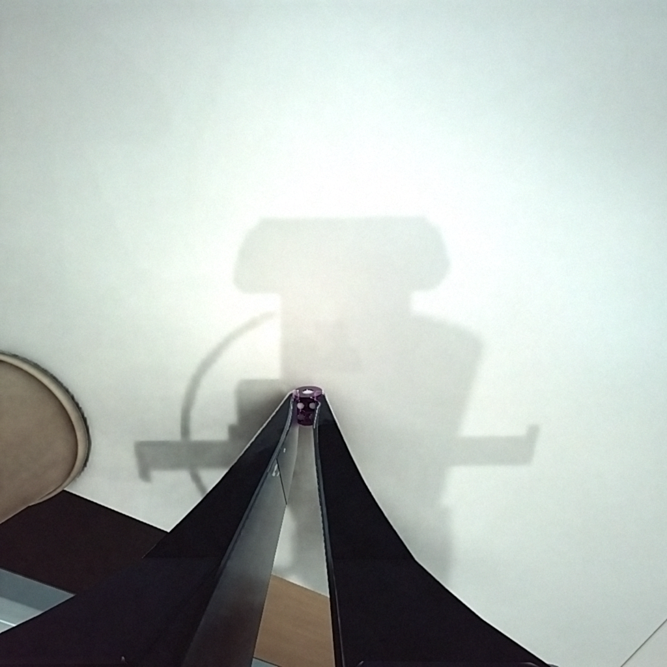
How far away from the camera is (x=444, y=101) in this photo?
0.094 metres

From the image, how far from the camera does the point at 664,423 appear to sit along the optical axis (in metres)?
0.118

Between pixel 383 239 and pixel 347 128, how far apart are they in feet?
0.134

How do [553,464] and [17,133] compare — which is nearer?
[17,133]

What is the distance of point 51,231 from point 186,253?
0.052 metres

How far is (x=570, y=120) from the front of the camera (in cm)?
9.5

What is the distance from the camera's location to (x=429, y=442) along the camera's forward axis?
0.119 meters

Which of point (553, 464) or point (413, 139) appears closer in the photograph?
point (413, 139)

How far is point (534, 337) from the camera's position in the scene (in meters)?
0.110

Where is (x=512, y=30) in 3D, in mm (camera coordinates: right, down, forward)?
(61, -104, 90)

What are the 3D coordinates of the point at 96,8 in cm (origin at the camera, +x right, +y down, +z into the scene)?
(-8.0, -10.9, 8.8)

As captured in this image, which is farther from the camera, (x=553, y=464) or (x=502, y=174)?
(x=553, y=464)

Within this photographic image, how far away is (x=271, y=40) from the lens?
9.0 cm

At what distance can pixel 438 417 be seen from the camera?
0.382 feet

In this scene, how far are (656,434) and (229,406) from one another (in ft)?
0.632

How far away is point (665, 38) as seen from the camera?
90 mm

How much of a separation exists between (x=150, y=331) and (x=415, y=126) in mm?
130

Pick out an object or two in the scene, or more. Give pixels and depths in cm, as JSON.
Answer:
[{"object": "purple die", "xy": [305, 402], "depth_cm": 10.1}]
